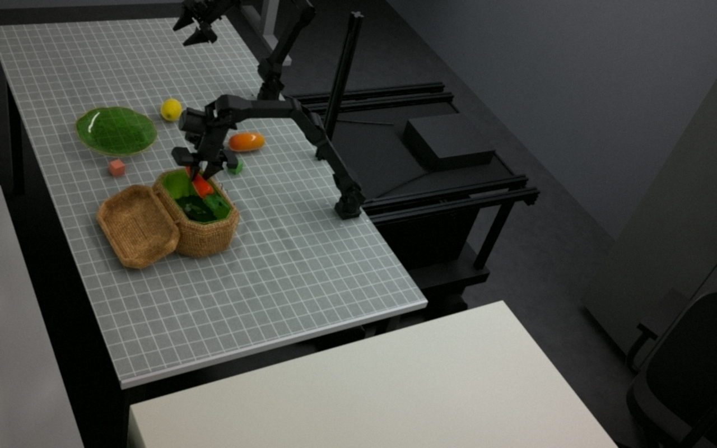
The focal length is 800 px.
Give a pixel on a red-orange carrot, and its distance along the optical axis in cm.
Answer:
(205, 190), 222.6 cm

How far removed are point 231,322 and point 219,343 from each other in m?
0.076

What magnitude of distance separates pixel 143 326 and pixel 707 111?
207.5cm

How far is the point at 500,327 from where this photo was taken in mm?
2326

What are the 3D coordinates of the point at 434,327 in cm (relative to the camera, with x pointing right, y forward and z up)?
(21.5, 226.7, -29.2)

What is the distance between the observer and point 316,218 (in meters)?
2.482

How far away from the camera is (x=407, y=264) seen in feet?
10.191

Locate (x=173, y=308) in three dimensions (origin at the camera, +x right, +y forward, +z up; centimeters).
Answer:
(-48.2, 209.3, -22.2)

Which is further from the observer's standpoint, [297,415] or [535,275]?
[535,275]

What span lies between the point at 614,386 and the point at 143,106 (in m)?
2.155

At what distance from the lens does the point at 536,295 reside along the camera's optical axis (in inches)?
141.08

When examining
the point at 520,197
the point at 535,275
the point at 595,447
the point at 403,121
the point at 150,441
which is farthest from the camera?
the point at 535,275

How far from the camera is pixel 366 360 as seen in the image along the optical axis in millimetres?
2122

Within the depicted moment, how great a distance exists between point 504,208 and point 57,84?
164.4 centimetres

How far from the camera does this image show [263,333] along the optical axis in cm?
210.3

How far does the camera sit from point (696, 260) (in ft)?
9.811

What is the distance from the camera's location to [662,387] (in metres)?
2.468

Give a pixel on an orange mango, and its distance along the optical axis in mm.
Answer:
[256,140], 2613 mm

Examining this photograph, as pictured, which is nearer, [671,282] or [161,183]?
[161,183]

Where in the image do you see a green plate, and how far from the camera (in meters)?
(113, 136), 2.534 meters
